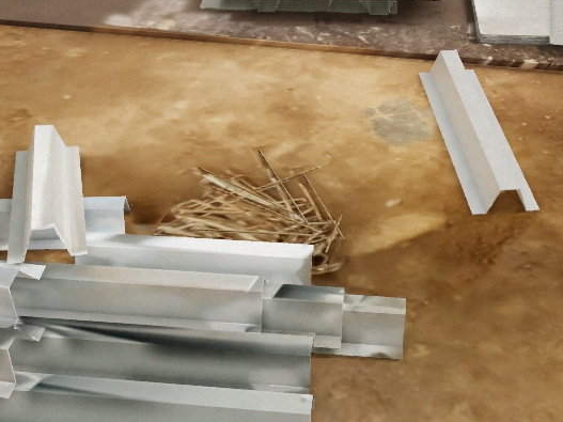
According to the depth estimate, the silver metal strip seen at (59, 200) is 927 millimeters from the camera.
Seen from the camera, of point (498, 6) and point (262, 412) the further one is point (498, 6).
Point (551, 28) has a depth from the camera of 1276 millimeters.
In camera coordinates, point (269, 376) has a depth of 810 millimeters.
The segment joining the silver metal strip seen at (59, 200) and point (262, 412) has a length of 331 millimeters.
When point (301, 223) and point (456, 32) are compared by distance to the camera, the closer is point (301, 223).
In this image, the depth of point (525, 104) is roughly 1178 millimeters.
